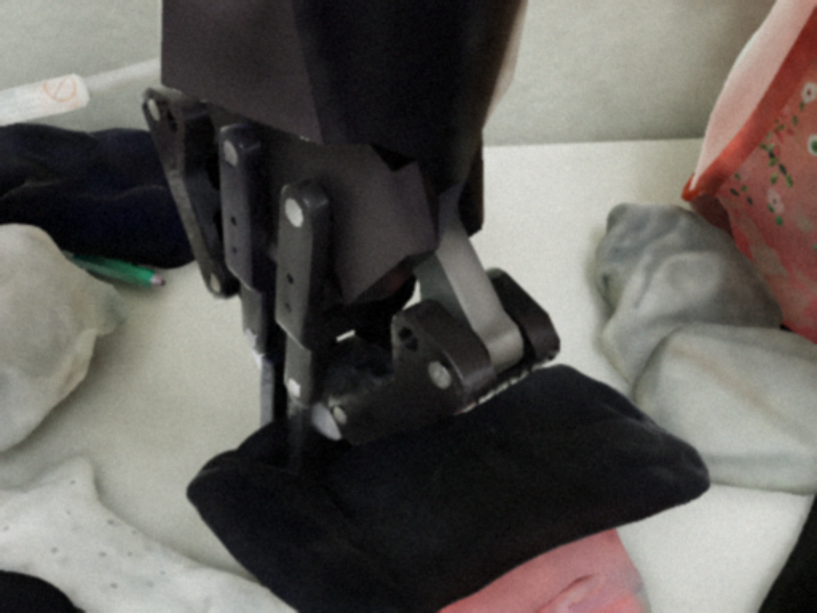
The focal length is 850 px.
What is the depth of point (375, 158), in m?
0.158
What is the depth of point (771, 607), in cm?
26.1
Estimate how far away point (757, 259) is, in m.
0.362
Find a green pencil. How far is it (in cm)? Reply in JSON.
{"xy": [99, 264], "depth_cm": 35.0}
